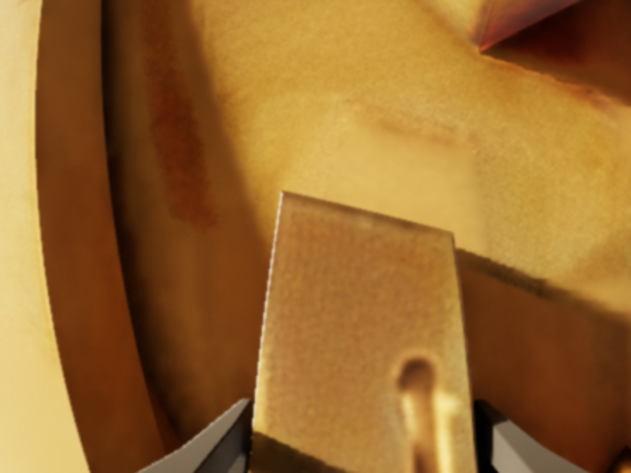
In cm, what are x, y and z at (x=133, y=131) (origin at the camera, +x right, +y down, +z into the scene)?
(-7.1, -4.1, 16.9)

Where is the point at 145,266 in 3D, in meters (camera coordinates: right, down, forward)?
(-0.063, 0.010, 0.165)

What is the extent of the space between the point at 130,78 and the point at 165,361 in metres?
0.111

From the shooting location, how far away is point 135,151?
169 mm

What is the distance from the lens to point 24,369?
0.379ft

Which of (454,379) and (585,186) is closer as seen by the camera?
(454,379)

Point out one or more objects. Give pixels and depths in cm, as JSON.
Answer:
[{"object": "long wooden block", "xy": [6, 192], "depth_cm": 12.6}]

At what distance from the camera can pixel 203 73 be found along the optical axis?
16.4 centimetres

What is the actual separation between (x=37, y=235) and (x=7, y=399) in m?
0.051

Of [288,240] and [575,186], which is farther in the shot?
[575,186]

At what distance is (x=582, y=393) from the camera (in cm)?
13.1

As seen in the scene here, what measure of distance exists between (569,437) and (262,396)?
106 mm

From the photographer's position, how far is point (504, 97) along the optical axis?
0.141 meters

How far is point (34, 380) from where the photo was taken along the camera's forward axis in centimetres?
11.4

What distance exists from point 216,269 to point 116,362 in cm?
4.7

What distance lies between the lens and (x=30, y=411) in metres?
0.114

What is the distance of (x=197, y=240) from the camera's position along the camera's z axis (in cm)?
16.1

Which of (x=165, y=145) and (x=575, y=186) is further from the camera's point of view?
(x=165, y=145)
